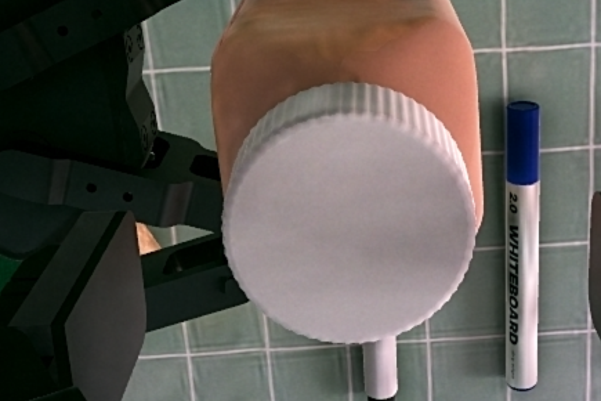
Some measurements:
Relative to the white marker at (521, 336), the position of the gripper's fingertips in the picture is higher.
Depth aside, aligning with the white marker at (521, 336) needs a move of 7.7 cm to the right and 17.4 cm down.
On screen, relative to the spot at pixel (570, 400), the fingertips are higher.
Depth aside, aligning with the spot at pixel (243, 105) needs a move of 2.1 cm to the left and 1.5 cm up.
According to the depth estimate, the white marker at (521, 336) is 47.1 cm from the camera.
